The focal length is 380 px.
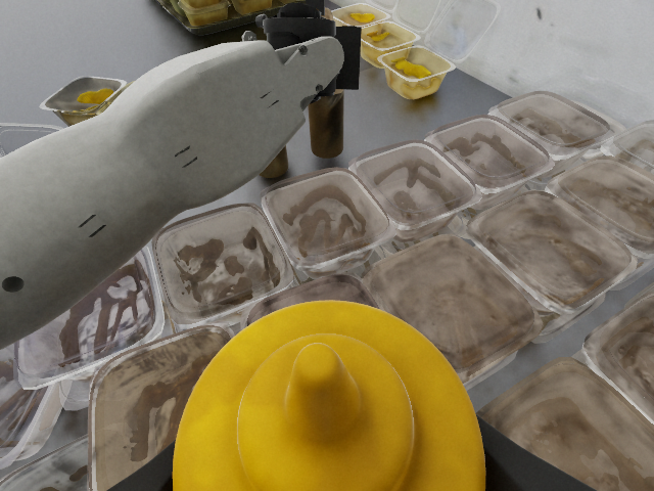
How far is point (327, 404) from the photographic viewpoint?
0.047 metres

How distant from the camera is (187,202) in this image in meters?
0.282

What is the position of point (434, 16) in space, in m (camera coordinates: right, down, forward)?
(0.240, -0.508, 0.838)

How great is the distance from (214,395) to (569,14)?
0.792 meters

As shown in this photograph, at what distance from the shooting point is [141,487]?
6.5 cm

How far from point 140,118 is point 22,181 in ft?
0.256

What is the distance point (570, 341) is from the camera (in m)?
0.425

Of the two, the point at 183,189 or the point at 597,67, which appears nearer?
the point at 183,189

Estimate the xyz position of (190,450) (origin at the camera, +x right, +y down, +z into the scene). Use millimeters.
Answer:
(-24, 36, 66)

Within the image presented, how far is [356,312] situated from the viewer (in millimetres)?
82

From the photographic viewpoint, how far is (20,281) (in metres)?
0.237

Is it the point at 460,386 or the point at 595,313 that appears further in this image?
the point at 595,313

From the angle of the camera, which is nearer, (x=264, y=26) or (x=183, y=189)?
(x=183, y=189)

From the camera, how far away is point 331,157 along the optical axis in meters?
0.621

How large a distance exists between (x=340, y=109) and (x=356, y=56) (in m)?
0.133

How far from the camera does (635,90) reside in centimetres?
58.1

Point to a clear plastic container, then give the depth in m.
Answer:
[433, 188], 0.418 m
